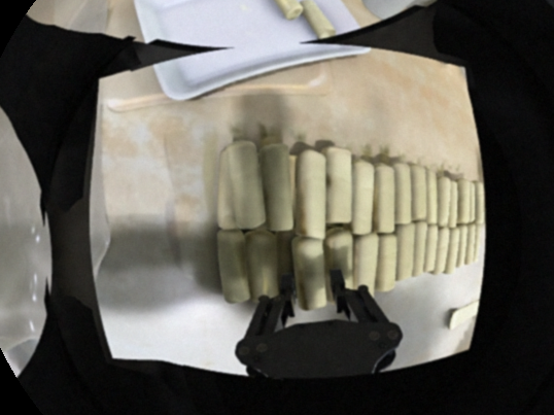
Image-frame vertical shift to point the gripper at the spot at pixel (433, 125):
up
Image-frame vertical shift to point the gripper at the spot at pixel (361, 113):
up
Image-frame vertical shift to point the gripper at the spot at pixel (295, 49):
up
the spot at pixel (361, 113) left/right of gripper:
right
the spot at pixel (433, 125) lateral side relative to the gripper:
right
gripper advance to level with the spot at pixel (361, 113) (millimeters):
139
